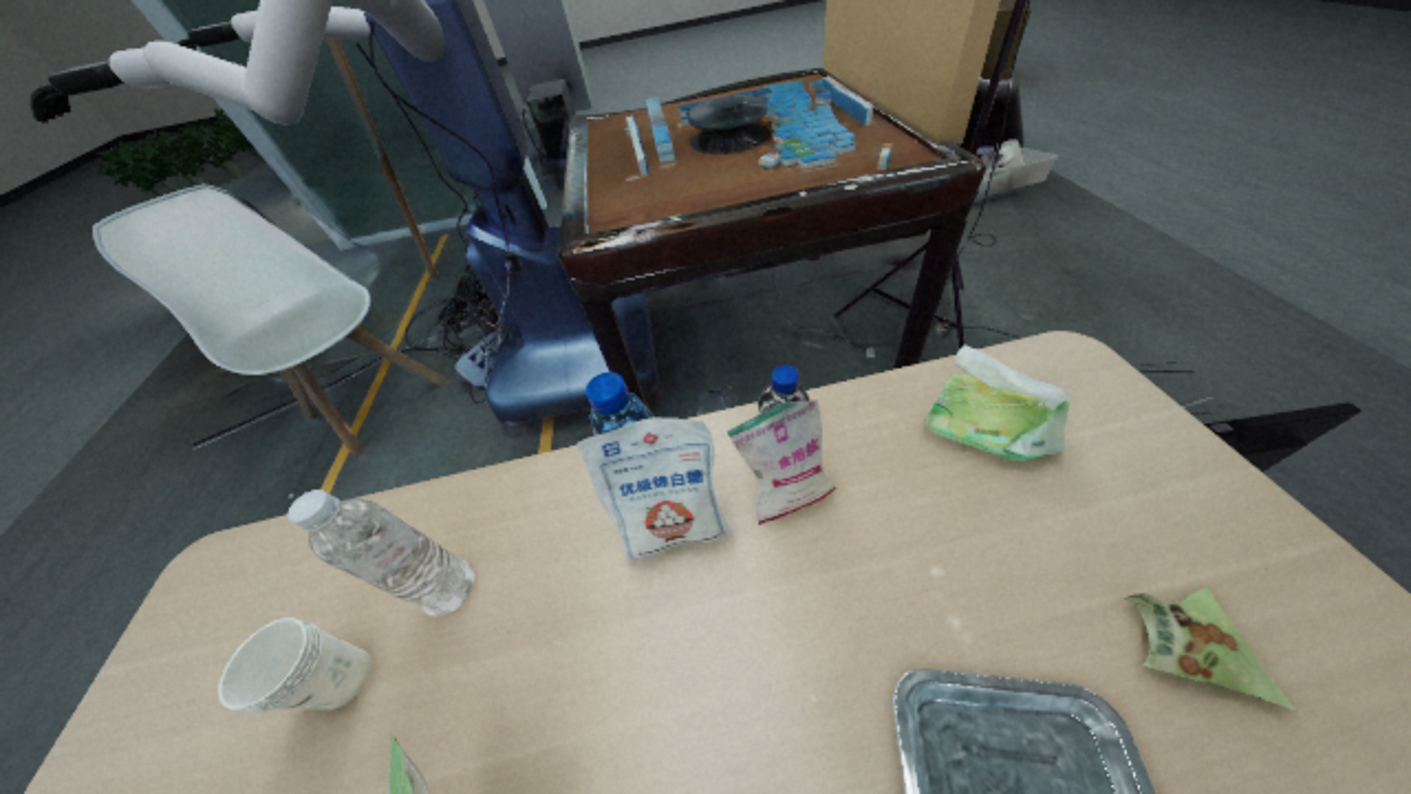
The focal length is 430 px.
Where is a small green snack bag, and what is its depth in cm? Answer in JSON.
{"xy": [1215, 651], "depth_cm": 38.2}
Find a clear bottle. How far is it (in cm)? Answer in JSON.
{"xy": [444, 581], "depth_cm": 48.3}
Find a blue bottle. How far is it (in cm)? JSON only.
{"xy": [605, 424], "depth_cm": 44.3}
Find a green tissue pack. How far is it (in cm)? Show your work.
Position in the image: (1037, 428)
Edges: (989, 451), (1005, 390)
Size in pixels = sqrt((1005 - 989)^2 + (451 - 390)^2) = 63 px
Physical size ≈ 7.8 cm
Distance from the camera = focal length * physical size / size in pixels = 430 * 7.8 / 63 = 53.2 cm
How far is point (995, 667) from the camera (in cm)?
41.5
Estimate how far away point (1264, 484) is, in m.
0.492
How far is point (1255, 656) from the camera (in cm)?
38.4
